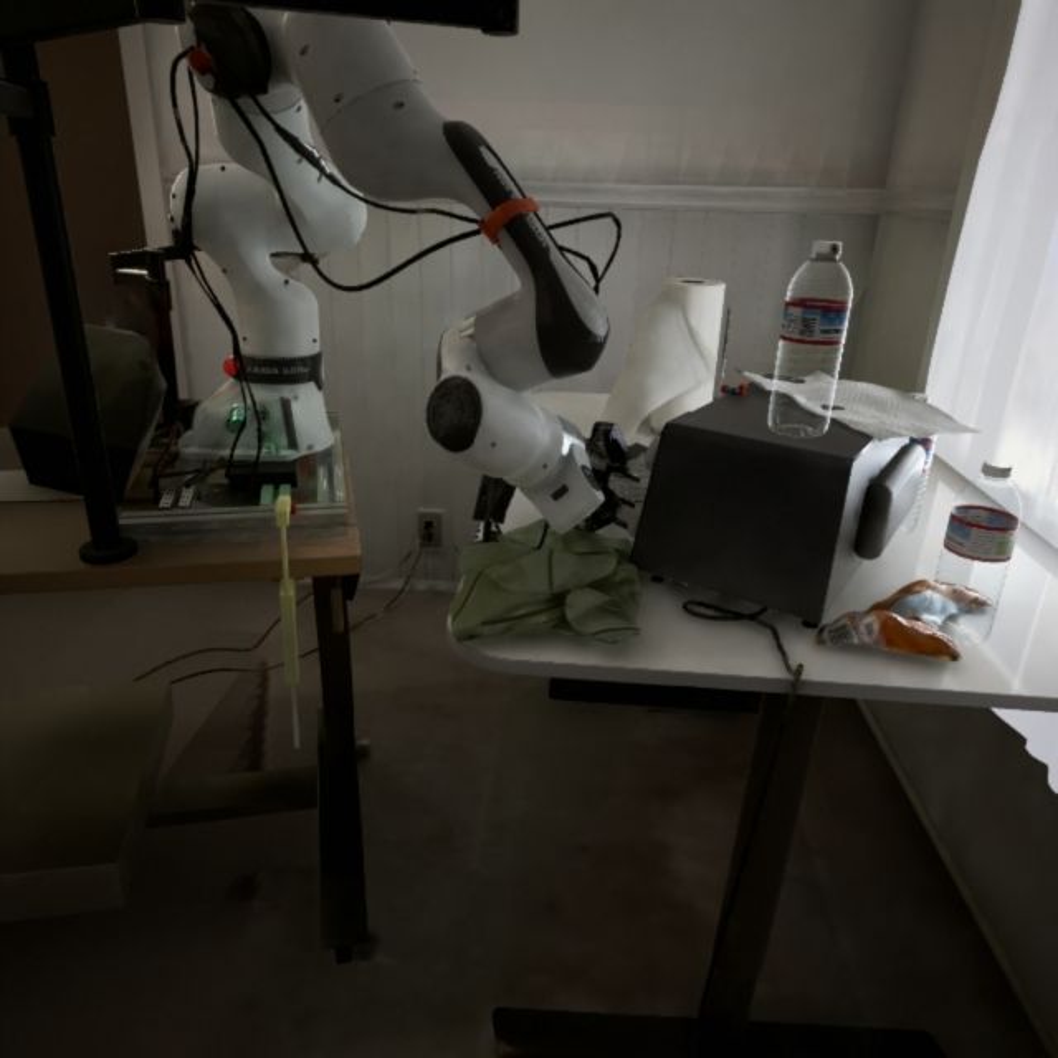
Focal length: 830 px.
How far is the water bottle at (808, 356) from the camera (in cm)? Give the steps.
Real size ≈ 18.2 cm
Opposite edges: (795, 438), (826, 254)
Size in pixels = √((826 − 795)² + (438 − 254)²) = 187 px
Distance = focal length × real size / size in pixels = 830 × 18.2 / 187 = 80.8 cm
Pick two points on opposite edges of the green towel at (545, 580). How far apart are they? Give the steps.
Real size ≈ 20.8 cm
Opposite edges: (462, 579), (639, 583)
Size in pixels = √((639 − 462)² + (583 − 579)²) = 177 px
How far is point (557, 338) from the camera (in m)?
0.771
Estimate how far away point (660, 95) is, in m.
2.078
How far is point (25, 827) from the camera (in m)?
1.258
